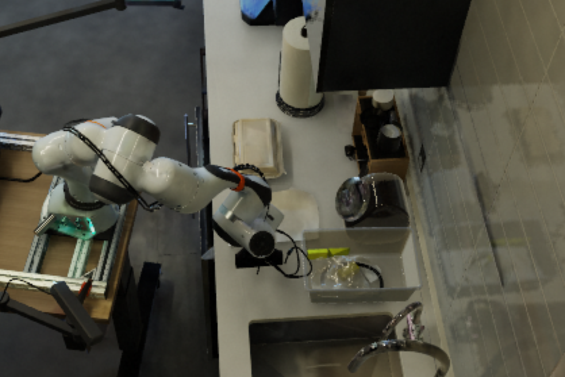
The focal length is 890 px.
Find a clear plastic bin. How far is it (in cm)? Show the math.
Location: (402, 258)
Endpoints: (302, 266), (418, 263)
Apparent span = √((418 - 302)² + (266 - 263)²) = 116 px
Actual span ≈ 32.7 cm
Depth = focal length · actual span / apparent span = 890 · 32.7 / 116 = 250.9 cm
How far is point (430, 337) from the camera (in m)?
2.47
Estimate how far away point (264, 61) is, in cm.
312.2
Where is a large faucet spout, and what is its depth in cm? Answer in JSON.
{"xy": [411, 346], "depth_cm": 205.6}
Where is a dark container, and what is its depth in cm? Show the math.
Location: (391, 210)
Endpoints: (376, 173), (376, 227)
Apparent span = 227 - 173 = 54 px
Actual span ≈ 15.5 cm
Depth = focal length · actual span / apparent span = 890 · 15.5 / 54 = 255.5 cm
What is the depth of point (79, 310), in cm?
201.9
